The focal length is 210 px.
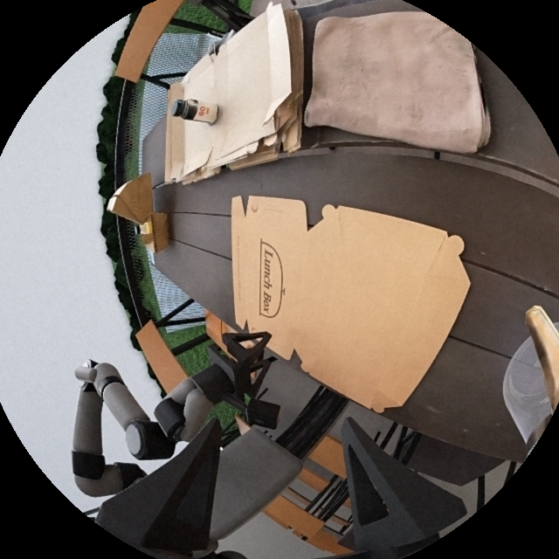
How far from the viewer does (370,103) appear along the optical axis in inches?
5.51

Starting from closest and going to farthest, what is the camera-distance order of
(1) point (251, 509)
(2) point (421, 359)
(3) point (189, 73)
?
(2) point (421, 359) → (1) point (251, 509) → (3) point (189, 73)

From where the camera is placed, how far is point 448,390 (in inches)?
6.94

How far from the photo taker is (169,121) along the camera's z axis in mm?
370

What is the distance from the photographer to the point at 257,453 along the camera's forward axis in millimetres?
358

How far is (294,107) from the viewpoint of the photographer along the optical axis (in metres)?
0.189

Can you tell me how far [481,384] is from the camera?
0.143 m

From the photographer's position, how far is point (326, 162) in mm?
214

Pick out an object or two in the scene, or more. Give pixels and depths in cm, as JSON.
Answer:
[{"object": "beige folded towel", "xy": [401, 76], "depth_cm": 10.5}, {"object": "chair", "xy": [156, 81], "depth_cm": 49.1}, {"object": "folded lunch box", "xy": [121, 208], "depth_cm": 44.0}, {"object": "cardboard box blank", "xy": [326, 290], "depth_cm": 26.7}, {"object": "flat cardboard box blanks", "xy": [252, 90], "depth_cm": 21.4}]

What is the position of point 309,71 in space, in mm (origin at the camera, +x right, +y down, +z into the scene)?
(39, -268, 174)

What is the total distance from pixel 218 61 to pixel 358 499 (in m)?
0.566

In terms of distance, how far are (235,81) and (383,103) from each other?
252 mm

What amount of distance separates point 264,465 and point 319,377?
0.851 feet

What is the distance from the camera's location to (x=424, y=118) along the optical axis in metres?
0.114

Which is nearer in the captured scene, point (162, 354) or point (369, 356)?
point (369, 356)

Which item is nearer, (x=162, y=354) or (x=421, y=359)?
(x=421, y=359)

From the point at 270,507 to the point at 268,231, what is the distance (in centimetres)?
119.6

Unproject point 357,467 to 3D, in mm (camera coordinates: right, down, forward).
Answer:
(38, 93, 69)
